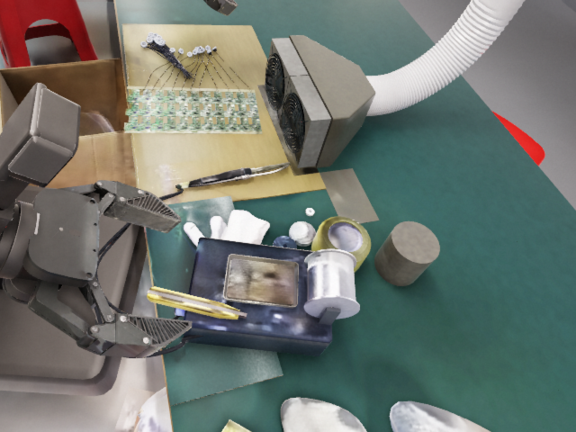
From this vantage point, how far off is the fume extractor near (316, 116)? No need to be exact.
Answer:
About 71 centimeters
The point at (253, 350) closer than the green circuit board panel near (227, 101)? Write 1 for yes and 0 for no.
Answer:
1
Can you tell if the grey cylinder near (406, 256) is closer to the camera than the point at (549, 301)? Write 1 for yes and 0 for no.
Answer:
1
